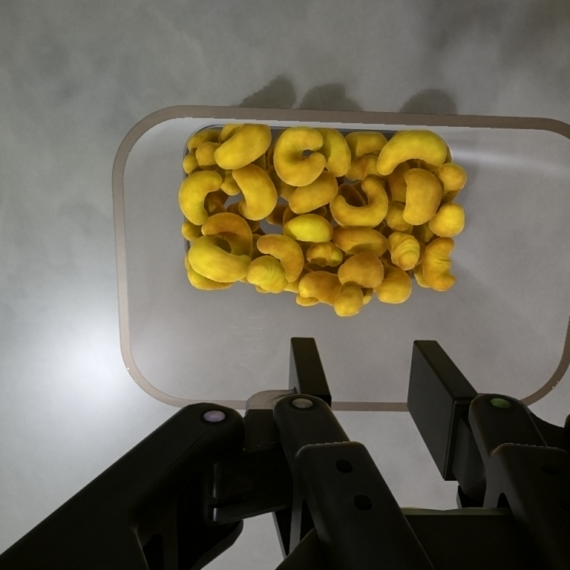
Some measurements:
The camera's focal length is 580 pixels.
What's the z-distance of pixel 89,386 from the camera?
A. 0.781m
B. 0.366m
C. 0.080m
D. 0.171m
B
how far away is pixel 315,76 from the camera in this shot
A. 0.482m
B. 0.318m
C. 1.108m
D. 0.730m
B
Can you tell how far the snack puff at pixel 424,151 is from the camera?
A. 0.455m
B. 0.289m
B
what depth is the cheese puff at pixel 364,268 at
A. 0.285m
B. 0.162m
A
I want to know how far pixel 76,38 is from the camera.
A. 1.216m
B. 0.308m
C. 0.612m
B
